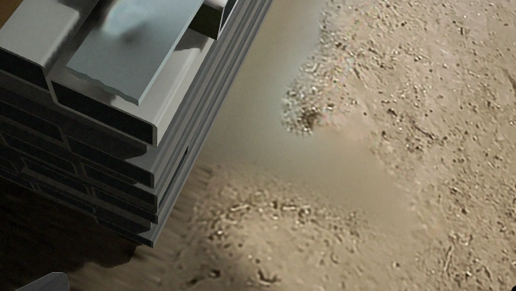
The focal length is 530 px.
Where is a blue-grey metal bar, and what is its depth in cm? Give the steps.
Position in the image: (148, 43)
Edges: (102, 15), (169, 57)
Span in pixels = sqrt((169 - 102)^2 + (57 - 15)^2) = 79 px
Physical span: about 4.1 cm
Depth = focal length * physical span / span in pixels = 530 * 4.1 / 79 = 27.5 cm
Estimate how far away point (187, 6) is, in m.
0.285
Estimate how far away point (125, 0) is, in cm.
27.9
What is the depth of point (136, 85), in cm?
26.1
